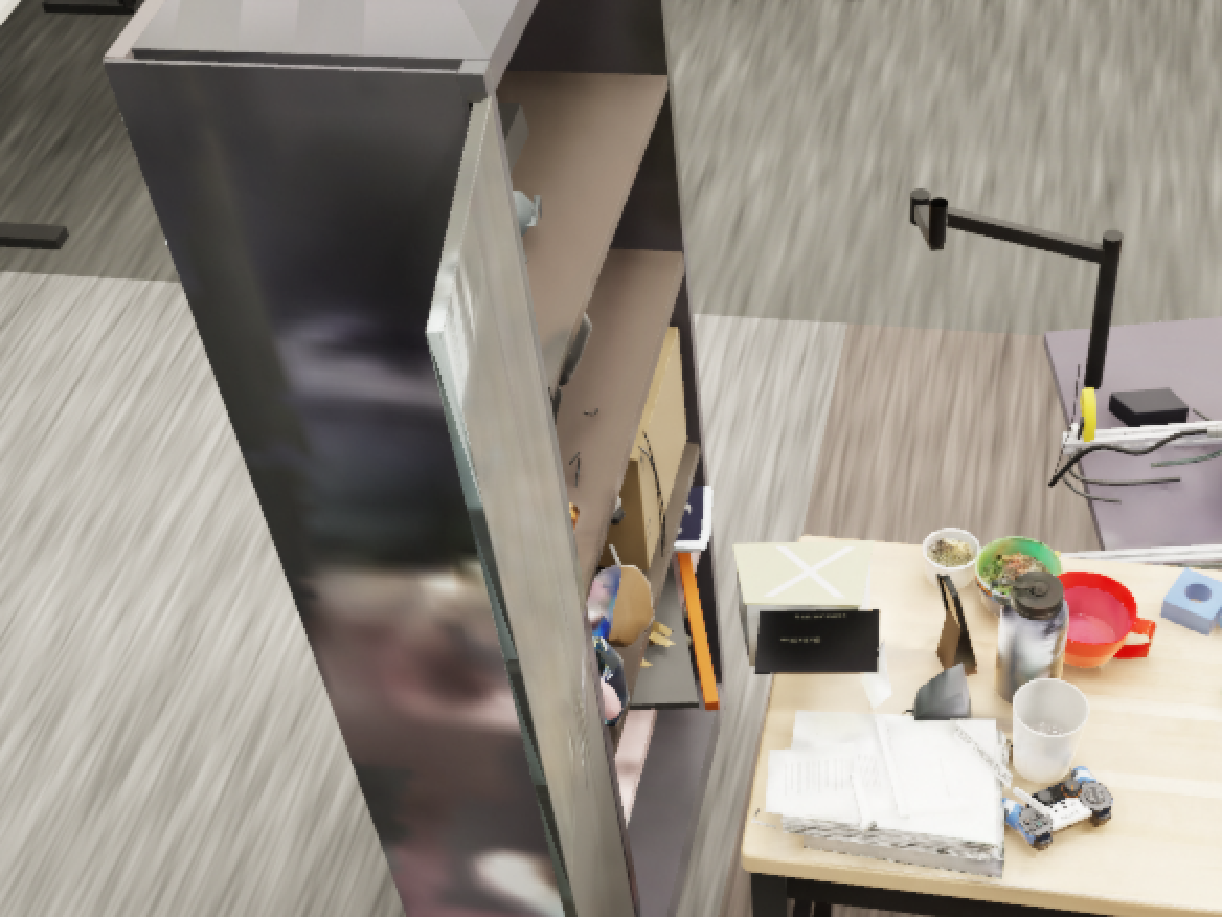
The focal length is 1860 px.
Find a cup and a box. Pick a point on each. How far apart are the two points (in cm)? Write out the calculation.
Cup: pixel (1043, 756), depth ≈ 246.3 cm
Box: pixel (819, 589), depth ≈ 259.9 cm
Difference across the image ≈ 35.9 cm
Depth difference = 259.9 − 246.3 = 13.6 cm
Distance = √(difference across the image² + depth difference²) = √(35.9² + 13.6²) = 38.4 cm
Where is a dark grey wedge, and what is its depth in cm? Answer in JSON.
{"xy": [946, 706], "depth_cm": 253.4}
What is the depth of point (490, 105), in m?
2.008
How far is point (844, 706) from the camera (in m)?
2.633
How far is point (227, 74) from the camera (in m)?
2.072
